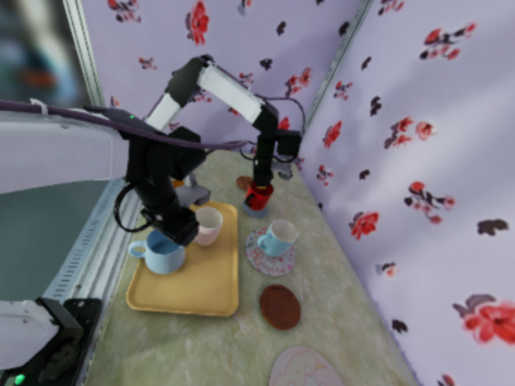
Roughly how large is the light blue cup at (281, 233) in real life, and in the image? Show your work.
Physical size ≈ 11.4 cm
Opposite edges: (265, 250), (291, 224)
Apparent size = √((291 − 265)² + (250 − 224)²) = 37 px
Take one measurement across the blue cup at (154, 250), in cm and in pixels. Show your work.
Physical size ≈ 12.3 cm
Opposite edges: (138, 241), (180, 266)
Apparent size = √((180 − 138)² + (266 − 241)²) = 49 px
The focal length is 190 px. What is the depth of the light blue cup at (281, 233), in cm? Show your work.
Depth = focal length × physical size ÷ apparent size = 190 × 11.4 ÷ 37 = 58.5 cm
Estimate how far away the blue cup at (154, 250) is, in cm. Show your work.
Depth = focal length × physical size ÷ apparent size = 190 × 12.3 ÷ 49 = 47.7 cm
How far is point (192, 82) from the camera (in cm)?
48.8
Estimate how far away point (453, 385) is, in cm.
40.8
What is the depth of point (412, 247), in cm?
50.5
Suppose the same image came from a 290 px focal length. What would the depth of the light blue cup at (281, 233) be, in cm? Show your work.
Depth = focal length × physical size ÷ apparent size = 290 × 11.4 ÷ 37 = 89.4 cm
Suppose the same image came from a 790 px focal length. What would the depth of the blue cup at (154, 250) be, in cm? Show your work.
Depth = focal length × physical size ÷ apparent size = 790 × 12.3 ÷ 49 = 198.3 cm
